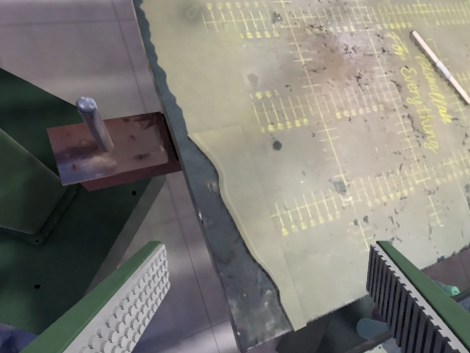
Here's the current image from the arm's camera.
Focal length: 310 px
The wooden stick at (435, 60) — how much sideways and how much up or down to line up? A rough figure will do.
right 22 centimetres, up 14 centimetres

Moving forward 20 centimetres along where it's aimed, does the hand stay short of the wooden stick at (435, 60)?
yes

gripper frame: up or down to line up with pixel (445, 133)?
up

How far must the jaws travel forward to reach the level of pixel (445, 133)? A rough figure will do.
approximately 26 centimetres

